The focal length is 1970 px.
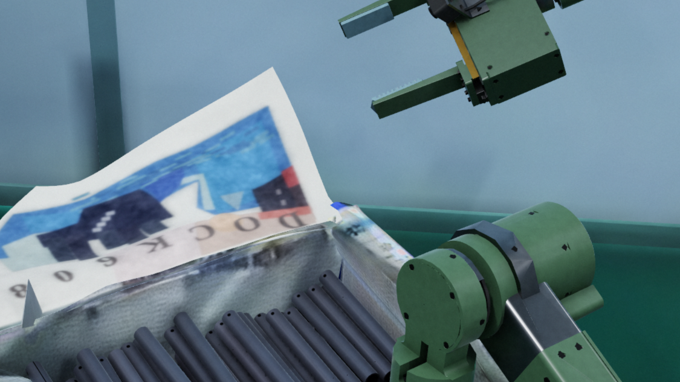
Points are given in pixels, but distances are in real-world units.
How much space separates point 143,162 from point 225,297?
0.19 m

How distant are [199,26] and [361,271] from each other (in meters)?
0.88

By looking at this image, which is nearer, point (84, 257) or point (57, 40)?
point (84, 257)

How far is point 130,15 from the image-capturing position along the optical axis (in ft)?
8.74

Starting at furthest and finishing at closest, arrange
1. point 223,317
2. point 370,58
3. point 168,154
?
point 370,58 → point 168,154 → point 223,317

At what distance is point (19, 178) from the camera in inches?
112.29

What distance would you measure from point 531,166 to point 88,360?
1.13 meters

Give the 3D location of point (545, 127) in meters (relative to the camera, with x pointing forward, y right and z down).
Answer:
(2.716, 0.283, -0.087)

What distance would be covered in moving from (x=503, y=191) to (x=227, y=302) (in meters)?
0.98

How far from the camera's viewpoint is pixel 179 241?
6.061 ft

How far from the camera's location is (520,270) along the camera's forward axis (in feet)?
3.27

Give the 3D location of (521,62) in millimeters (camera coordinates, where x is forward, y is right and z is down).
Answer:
(1662, 153, -108)

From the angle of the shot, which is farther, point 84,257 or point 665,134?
point 665,134

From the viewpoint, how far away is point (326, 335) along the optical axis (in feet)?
6.08

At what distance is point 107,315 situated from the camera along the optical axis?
5.909ft

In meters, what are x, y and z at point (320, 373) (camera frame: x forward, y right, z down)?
(1.807, -0.018, 0.167)

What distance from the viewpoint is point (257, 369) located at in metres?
1.81

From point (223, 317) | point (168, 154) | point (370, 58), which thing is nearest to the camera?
point (223, 317)

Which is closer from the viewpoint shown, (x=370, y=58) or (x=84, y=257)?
(x=84, y=257)

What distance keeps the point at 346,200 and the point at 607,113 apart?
1.303 feet

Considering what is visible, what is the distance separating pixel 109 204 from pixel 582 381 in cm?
101.0

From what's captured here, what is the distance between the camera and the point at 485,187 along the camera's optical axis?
109.75 inches

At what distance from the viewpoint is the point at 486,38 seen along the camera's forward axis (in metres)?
1.68
